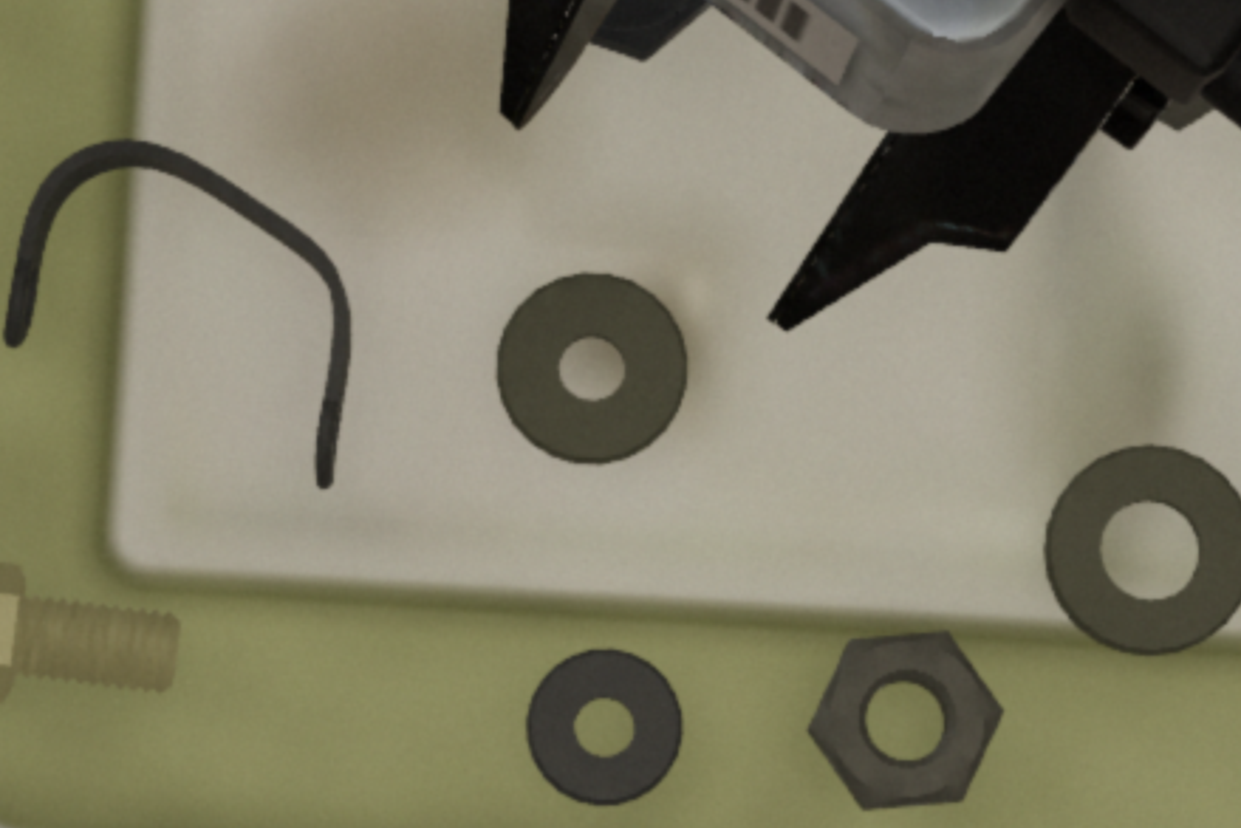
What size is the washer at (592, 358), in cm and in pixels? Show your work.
True size ≈ 1.6 cm
Edge pixels: (582, 463), (601, 274)
Size in pixels = √((601 − 582)² + (463 − 274)²) = 190 px
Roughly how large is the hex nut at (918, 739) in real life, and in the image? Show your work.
True size ≈ 1.6 cm
Edge pixels: (849, 641), (960, 799)
Size in pixels = √((960 − 849)² + (799 − 641)²) = 193 px
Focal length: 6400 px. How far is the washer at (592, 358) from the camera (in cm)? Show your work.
Distance = focal length × true size ÷ size in pixels = 6400 × 1.6 ÷ 190 = 53.9 cm
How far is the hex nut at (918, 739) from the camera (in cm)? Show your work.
Distance = focal length × true size ÷ size in pixels = 6400 × 1.6 ÷ 193 = 53.1 cm
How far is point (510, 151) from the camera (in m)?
0.535
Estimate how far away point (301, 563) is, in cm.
53.1
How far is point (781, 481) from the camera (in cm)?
53.3
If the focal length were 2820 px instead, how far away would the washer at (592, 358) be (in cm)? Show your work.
Distance = focal length × true size ÷ size in pixels = 2820 × 1.6 ÷ 190 = 23.7 cm
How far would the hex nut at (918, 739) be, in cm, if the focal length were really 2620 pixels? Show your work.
Distance = focal length × true size ÷ size in pixels = 2620 × 1.6 ÷ 193 = 21.7 cm
